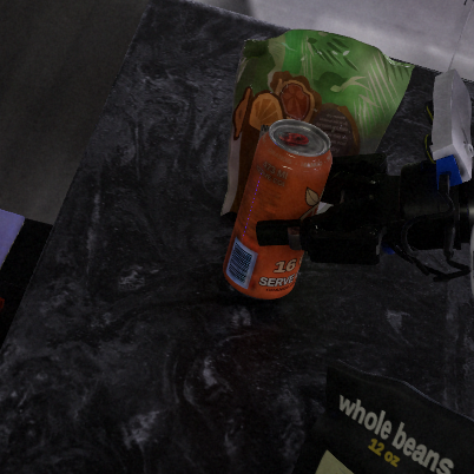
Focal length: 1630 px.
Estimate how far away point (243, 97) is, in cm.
150.0
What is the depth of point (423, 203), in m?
1.372
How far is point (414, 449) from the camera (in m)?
1.176
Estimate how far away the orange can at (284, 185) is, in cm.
143.6
